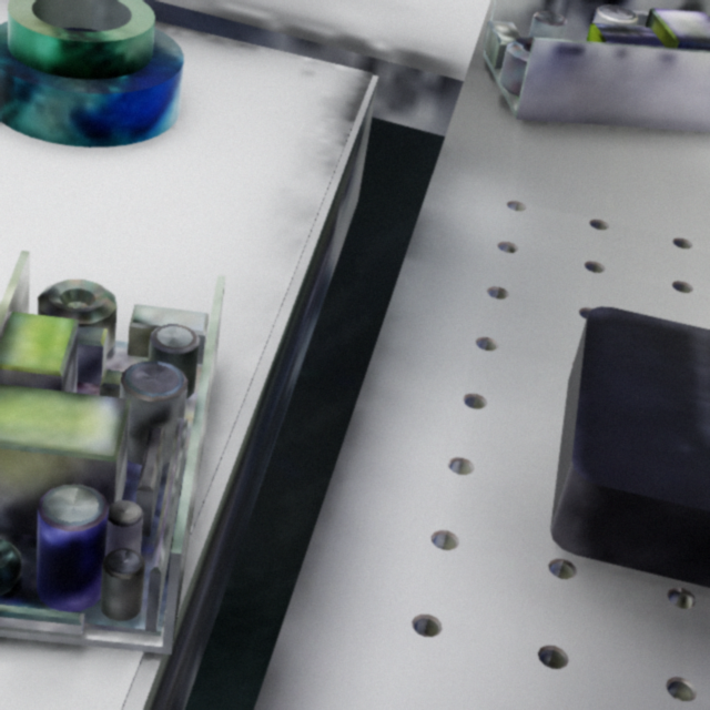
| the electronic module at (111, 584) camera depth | 27 cm |
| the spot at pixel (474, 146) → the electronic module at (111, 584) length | 22 cm |
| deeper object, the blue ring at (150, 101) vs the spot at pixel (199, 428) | the blue ring at (150, 101) |
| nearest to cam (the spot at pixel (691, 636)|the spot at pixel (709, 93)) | the spot at pixel (691, 636) |
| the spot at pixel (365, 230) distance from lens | 191 cm |
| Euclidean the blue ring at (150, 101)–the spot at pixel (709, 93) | 19 cm |
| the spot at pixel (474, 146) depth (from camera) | 44 cm |
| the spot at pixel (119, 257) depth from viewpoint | 40 cm |
